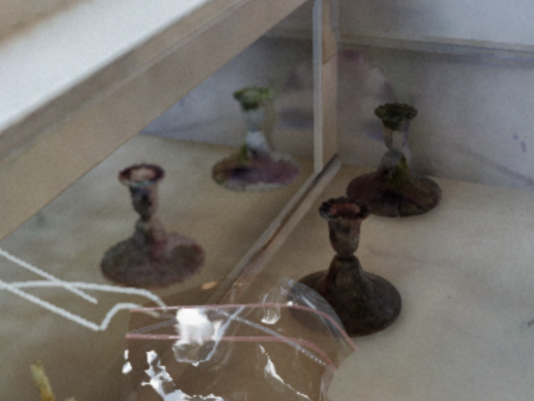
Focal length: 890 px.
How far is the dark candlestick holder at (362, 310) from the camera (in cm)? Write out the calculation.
Physical size ≈ 10.9 cm
Edge pixels: (321, 204), (365, 336)
Apparent size = √((365 − 321)² + (336 − 204)²) = 139 px
Distance from the camera = focal length × physical size ÷ apparent size = 890 × 10.9 ÷ 139 = 69.8 cm
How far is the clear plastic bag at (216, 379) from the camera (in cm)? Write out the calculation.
Physical size ≈ 13.3 cm
Edge pixels: (123, 371), (327, 390)
Apparent size = √((327 − 123)² + (390 − 371)²) = 205 px
Distance from the camera = focal length × physical size ÷ apparent size = 890 × 13.3 ÷ 205 = 57.7 cm
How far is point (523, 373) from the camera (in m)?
0.656
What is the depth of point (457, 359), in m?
0.674
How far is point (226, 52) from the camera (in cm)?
64.7
